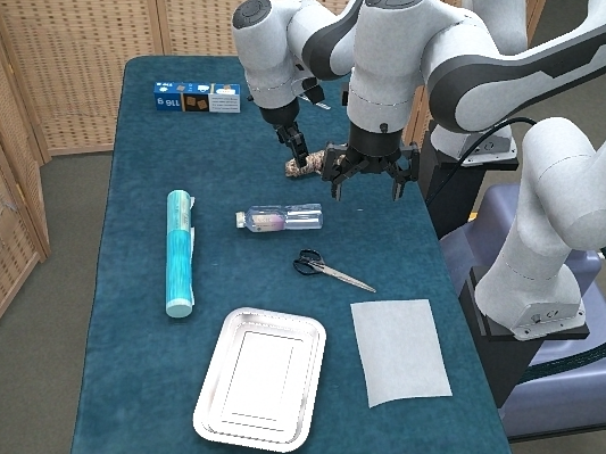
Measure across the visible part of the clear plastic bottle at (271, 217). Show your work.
Physical size ≈ 16.5 cm
Edge pixels: (244, 219), (322, 216)
Size in the image = sqrt((322 - 244)^2 + (219 - 216)^2) = 78 px
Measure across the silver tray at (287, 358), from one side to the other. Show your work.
Physical size ≈ 19.1 cm
Edge pixels: (208, 369), (316, 389)
Size in the image = sqrt((316 - 208)^2 + (389 - 369)^2) = 110 px
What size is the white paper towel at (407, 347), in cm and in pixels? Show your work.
Physical size ≈ 15.6 cm
Edge pixels: (360, 357), (438, 342)
Size in the image = sqrt((438 - 360)^2 + (357 - 342)^2) = 79 px
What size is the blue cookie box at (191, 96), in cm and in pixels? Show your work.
Physical size ≈ 21.0 cm
Edge pixels: (154, 96), (239, 98)
Size in the image = sqrt((239 - 154)^2 + (98 - 96)^2) = 85 px
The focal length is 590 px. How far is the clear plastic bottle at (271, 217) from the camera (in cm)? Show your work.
Distance = focal length * physical size / size in the image = 590 * 16.5 / 78 = 124.8 cm
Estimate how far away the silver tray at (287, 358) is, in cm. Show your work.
Distance = focal length * physical size / size in the image = 590 * 19.1 / 110 = 102.4 cm
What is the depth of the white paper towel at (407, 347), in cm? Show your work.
Distance = focal length * physical size / size in the image = 590 * 15.6 / 79 = 116.5 cm
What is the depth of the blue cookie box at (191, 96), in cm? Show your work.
Distance = focal length * physical size / size in the image = 590 * 21.0 / 85 = 145.8 cm
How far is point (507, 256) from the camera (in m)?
1.073
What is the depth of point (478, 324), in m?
1.179
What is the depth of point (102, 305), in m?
1.106
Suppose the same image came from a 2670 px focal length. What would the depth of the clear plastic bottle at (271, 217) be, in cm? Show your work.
Distance = focal length * physical size / size in the image = 2670 * 16.5 / 78 = 564.8 cm
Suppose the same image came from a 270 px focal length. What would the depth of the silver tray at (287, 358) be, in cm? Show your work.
Distance = focal length * physical size / size in the image = 270 * 19.1 / 110 = 46.9 cm
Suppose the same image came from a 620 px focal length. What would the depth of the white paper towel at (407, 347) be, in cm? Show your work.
Distance = focal length * physical size / size in the image = 620 * 15.6 / 79 = 122.4 cm
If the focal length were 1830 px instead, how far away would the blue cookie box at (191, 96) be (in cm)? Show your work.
Distance = focal length * physical size / size in the image = 1830 * 21.0 / 85 = 452.1 cm
